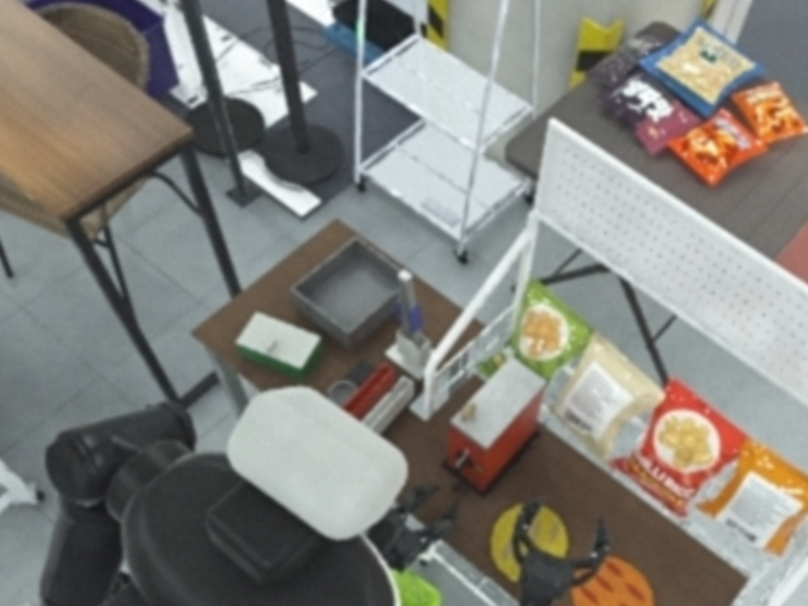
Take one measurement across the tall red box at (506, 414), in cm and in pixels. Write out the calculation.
Real span ≈ 21.6 cm
Edges: (457, 472), (540, 376)
Apparent span = √((540 - 457)² + (472 - 376)²) = 127 px
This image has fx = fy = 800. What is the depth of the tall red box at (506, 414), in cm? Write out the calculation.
Depth = focal length · real span / apparent span = 800 · 21.6 / 127 = 136.1 cm
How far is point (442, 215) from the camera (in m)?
2.756
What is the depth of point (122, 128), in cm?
177.7
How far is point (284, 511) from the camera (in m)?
0.748
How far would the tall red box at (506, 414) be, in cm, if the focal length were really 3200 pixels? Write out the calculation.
Depth = focal length · real span / apparent span = 3200 · 21.6 / 127 = 544.3 cm
